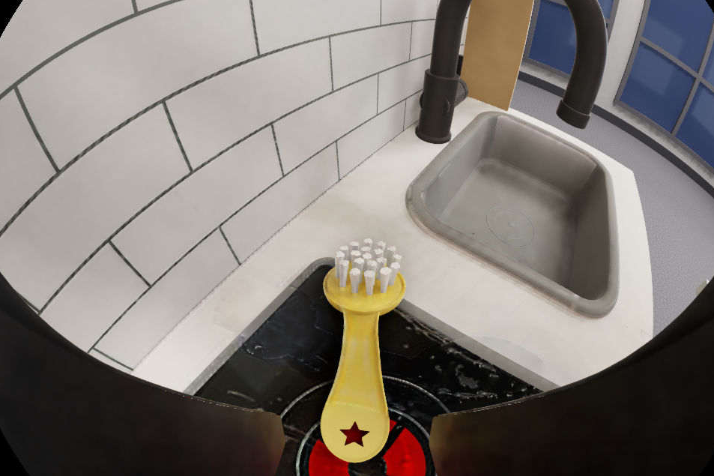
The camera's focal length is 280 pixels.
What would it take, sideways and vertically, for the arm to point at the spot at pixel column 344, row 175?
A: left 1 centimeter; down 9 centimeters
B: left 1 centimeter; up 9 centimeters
B
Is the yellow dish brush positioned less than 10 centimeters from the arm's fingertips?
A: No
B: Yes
B
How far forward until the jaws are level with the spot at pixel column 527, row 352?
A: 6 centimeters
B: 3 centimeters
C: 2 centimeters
A
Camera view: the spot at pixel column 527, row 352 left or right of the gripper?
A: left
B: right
B
